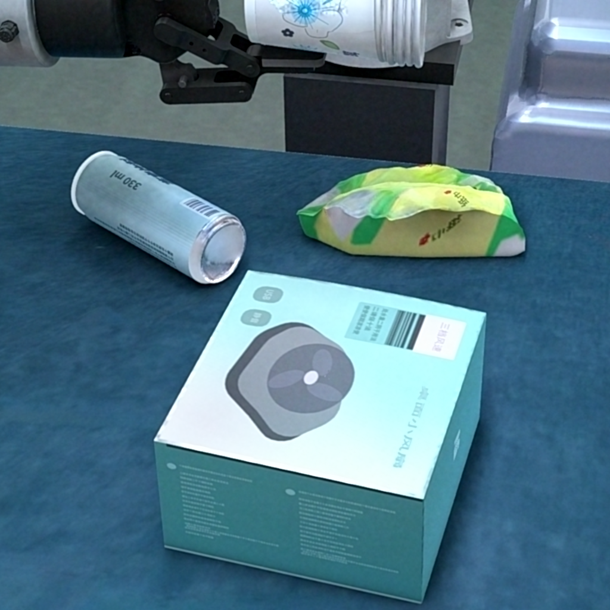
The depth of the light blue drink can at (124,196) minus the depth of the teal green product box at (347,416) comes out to 255 mm.
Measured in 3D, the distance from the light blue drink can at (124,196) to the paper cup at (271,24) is 285 mm.
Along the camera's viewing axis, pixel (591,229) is 1144 mm out.
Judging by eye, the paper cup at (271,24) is 857 mm from the camera.
